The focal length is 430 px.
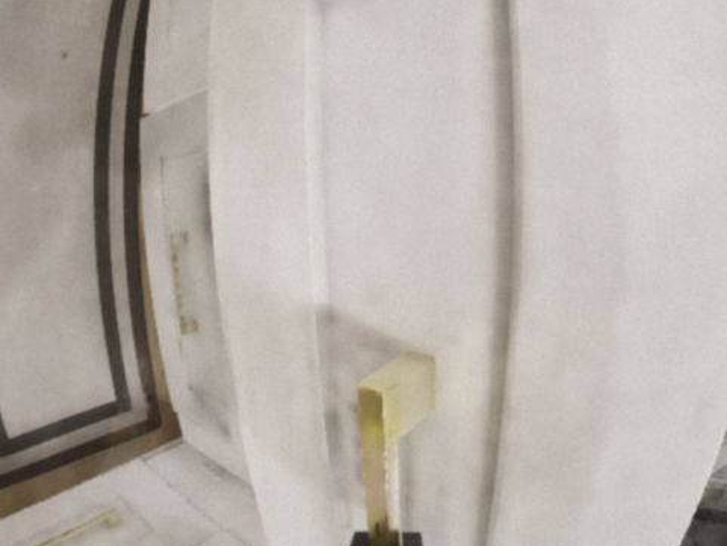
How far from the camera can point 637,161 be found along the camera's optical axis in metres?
0.075

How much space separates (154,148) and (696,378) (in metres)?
0.704

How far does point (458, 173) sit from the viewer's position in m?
0.105

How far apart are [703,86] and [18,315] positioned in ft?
2.813

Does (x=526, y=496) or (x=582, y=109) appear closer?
(x=582, y=109)

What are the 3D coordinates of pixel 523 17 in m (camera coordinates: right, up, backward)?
(0.036, 0.060, -0.083)

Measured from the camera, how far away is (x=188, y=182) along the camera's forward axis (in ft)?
1.855

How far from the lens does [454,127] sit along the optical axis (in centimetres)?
10.3

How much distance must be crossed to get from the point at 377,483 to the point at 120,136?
0.832 m

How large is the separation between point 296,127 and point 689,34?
0.365ft

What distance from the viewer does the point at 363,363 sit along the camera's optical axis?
5.37 inches

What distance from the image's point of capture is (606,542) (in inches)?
3.57

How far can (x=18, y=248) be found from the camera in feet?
1.901

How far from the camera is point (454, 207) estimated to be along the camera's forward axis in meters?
0.108

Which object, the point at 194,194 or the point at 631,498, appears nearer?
the point at 631,498

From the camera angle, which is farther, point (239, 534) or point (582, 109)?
point (239, 534)

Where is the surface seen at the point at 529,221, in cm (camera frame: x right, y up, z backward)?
(3.8, 1.2, -9.3)
